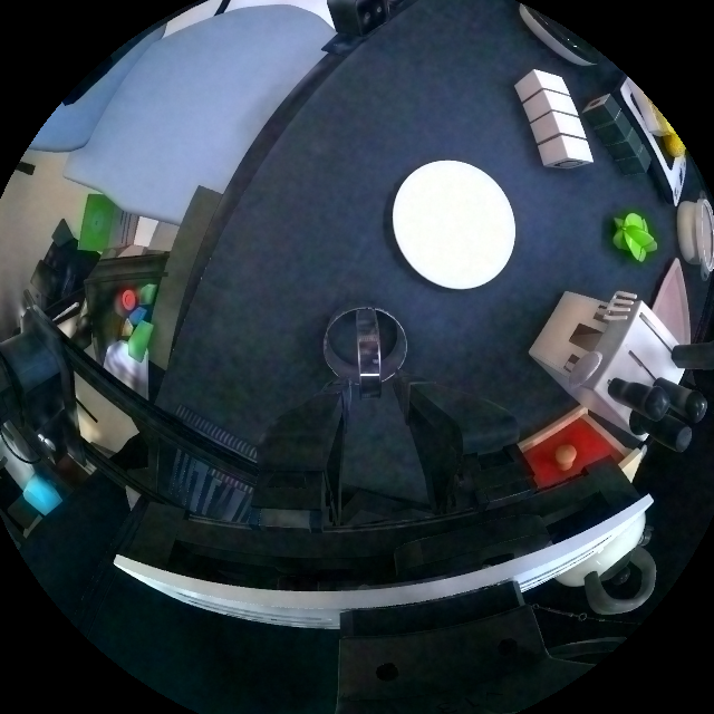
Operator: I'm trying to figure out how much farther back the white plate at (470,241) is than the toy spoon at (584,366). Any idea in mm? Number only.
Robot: 58
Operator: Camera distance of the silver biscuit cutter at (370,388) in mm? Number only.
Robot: 143
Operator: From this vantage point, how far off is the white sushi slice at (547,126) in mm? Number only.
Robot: 123
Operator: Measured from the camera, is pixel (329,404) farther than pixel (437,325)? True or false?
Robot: False
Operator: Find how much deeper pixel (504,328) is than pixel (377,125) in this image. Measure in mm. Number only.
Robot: 60
